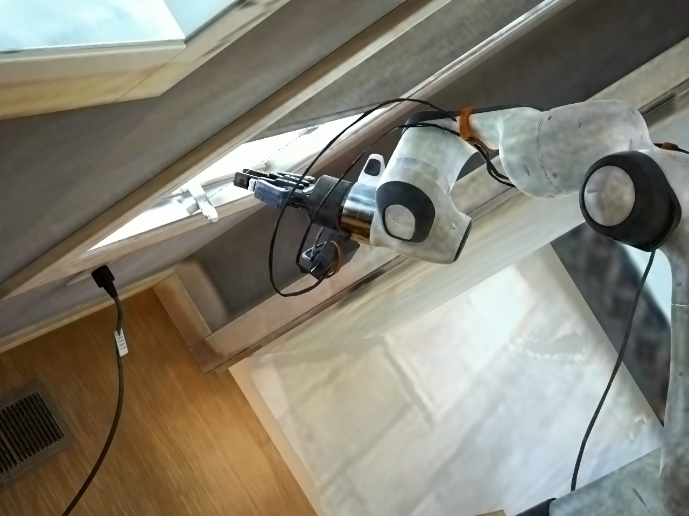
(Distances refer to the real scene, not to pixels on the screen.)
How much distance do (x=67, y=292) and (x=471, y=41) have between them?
30.25 inches

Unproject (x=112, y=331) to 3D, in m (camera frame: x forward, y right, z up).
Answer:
(2.646, -0.465, -0.147)

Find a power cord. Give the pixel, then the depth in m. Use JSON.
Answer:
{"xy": [121, 350], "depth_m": 2.061}

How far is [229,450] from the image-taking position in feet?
9.108

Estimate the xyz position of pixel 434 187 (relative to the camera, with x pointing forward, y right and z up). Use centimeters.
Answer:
(179.5, 12.3, 9.6)

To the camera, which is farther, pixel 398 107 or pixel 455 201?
pixel 455 201

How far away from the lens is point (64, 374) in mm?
2445

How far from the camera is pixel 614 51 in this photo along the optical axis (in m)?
2.448

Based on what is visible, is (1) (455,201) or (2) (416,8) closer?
(2) (416,8)

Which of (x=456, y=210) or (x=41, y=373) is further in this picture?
(x=41, y=373)

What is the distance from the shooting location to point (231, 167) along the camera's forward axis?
7.038 ft

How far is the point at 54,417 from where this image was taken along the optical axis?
2.351 m

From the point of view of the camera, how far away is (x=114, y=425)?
6.806ft

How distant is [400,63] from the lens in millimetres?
1823

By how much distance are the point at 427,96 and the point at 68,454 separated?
37.41 inches

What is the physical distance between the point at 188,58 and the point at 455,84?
1595 millimetres

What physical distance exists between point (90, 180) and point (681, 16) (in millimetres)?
1409

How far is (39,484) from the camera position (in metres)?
2.232
